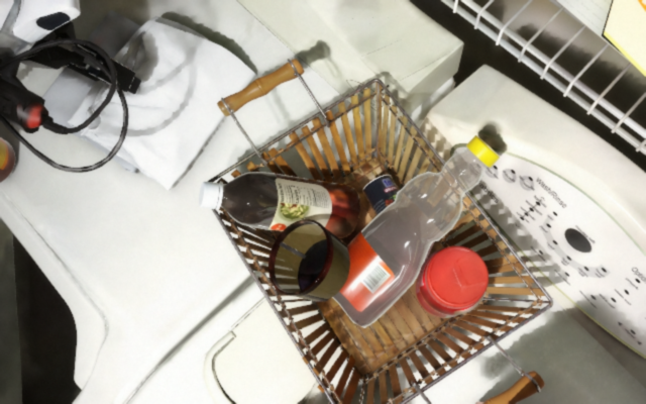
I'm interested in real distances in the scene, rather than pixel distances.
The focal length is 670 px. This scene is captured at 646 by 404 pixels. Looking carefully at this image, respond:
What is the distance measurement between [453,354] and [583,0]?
0.433m

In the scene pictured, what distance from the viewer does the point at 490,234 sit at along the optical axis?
74.6cm

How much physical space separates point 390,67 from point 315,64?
126 millimetres

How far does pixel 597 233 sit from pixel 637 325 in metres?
0.116

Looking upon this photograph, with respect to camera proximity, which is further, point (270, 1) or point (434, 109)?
point (270, 1)

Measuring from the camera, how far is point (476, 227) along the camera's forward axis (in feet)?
2.503

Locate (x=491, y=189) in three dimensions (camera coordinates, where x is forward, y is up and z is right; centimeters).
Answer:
(80.1, 1.5, 20.0)

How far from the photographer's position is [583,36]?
1.058 metres

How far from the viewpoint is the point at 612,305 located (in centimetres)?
75.2

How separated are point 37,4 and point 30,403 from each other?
134.9 cm

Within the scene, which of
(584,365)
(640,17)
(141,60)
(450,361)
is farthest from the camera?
(141,60)

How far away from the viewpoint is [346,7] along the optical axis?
87.7cm

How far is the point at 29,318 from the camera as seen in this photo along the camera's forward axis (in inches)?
70.51

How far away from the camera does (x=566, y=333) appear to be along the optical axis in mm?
799

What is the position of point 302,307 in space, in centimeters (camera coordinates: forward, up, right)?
(78.7, -12.3, -2.4)

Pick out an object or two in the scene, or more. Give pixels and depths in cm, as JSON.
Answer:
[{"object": "translucent container", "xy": [306, 241], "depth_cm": 80.0}, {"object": "white capped bottle", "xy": [266, 209], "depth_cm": 75.6}, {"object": "clear bottle", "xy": [434, 205], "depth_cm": 71.9}, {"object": "wicker basket", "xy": [363, 348], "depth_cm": 79.7}]

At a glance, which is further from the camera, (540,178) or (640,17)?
(540,178)

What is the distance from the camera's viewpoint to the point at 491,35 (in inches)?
23.99
